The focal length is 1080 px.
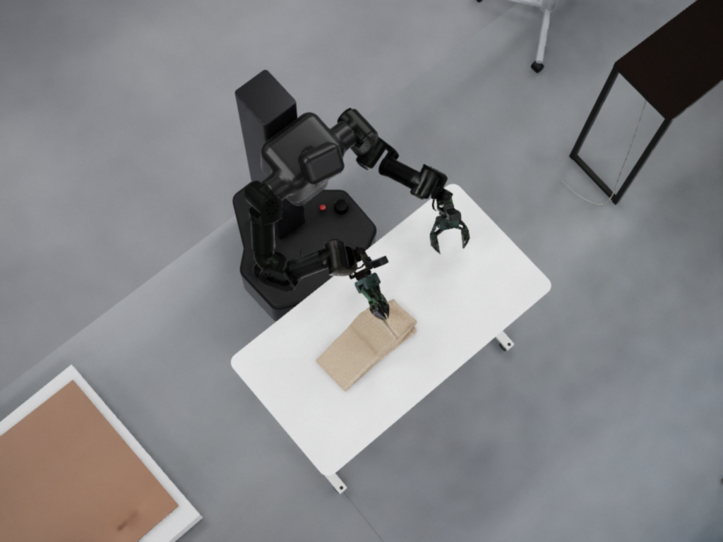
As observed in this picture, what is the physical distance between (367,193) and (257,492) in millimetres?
1538

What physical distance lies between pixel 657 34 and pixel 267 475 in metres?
2.56

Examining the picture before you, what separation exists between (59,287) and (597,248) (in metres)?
2.58

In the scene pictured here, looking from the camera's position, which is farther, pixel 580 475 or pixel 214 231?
pixel 214 231

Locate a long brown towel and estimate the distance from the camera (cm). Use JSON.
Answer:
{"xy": [367, 332], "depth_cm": 409.4}

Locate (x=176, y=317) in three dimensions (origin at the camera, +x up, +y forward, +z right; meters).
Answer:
(-0.220, 5.057, -0.870)

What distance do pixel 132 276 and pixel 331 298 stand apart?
1.27 metres

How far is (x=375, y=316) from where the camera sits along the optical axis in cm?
402.1

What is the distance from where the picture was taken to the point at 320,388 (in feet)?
13.67

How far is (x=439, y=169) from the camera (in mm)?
5342

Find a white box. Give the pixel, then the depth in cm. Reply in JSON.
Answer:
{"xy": [180, 521], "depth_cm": 464.6}

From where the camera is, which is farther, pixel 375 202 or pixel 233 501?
pixel 375 202

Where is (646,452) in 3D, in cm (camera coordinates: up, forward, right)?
(-82.6, 491.5, 129.9)

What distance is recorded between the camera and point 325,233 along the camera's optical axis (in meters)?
4.88

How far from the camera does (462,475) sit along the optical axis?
4.86 meters

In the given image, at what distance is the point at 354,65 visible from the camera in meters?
5.52

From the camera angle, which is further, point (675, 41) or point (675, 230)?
point (675, 230)

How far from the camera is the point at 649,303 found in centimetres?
514.7

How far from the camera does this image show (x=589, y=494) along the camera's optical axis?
484.5cm
